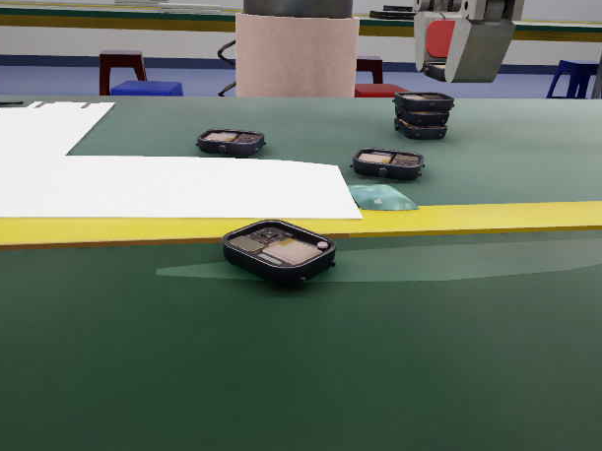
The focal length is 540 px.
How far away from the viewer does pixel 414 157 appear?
36.5cm

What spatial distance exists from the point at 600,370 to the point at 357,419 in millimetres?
87

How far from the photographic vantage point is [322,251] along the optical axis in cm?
23.5

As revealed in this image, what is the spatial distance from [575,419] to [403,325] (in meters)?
0.063

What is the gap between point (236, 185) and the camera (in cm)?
31.4

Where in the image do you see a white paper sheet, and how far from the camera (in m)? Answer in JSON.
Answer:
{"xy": [159, 180], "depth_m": 0.315}

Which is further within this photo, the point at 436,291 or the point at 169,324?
the point at 436,291

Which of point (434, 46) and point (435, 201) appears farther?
point (434, 46)

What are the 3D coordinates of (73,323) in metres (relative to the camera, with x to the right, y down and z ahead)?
(-0.081, 0.035, 0.192)

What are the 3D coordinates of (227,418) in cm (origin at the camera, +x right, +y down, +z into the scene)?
(-2.1, 5.4, 15.2)

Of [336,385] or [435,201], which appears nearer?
[336,385]

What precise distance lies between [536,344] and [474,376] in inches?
1.31

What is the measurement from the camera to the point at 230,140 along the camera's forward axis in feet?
1.275

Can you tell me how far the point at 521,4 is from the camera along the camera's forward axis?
37.4 centimetres

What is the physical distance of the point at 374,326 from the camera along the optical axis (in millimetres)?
197

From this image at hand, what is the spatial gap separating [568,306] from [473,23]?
24.1cm

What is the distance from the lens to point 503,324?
201mm

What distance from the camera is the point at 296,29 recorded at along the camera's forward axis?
618 mm
